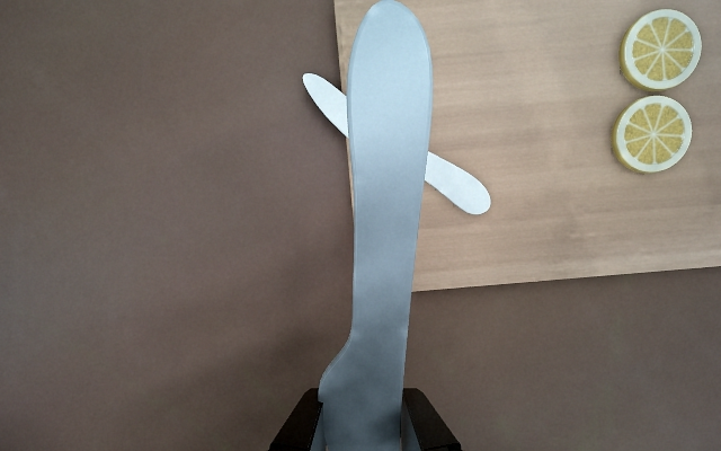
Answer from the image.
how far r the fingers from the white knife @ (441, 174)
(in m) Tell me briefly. roughly 0.185 m
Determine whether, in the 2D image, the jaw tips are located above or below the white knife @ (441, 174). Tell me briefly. In the 2D image, the jaw tips are below the white knife @ (441, 174).
